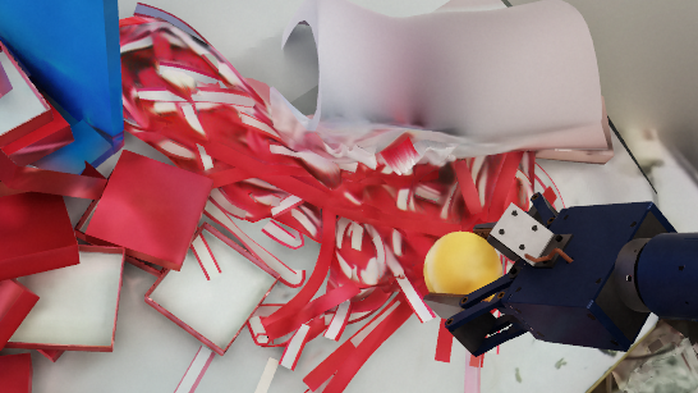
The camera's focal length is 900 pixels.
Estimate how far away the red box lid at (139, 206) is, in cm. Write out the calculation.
Actual span ≈ 9.0 cm
Opposite edges: (102, 194), (196, 226)
Apparent span = √((196 - 102)² + (226 - 194)²) = 99 px
Distance from the camera = focal length × actual span / apparent span = 900 × 9.0 / 99 = 81.8 cm
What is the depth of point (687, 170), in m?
1.062
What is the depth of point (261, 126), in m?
0.899
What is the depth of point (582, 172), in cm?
102.3
